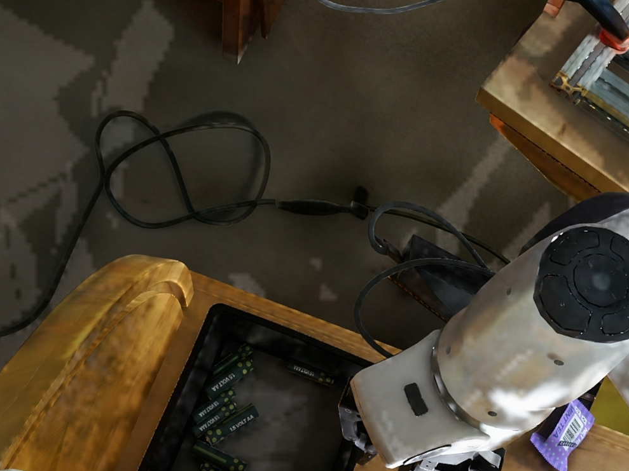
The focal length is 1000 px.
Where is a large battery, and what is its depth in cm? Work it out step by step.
Position in the image: (222, 430)
Opposite edges: (206, 439), (256, 408)
Apparent span = sqrt((256 - 206)**2 + (439 - 408)**2) = 59 px
Physical span ~ 5.1 cm
Distance = focal length * physical span / apparent span = 1000 * 5.1 / 59 = 86.4 cm
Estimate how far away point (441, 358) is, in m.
0.637
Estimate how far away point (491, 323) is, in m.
0.575
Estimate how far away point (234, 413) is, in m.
0.901
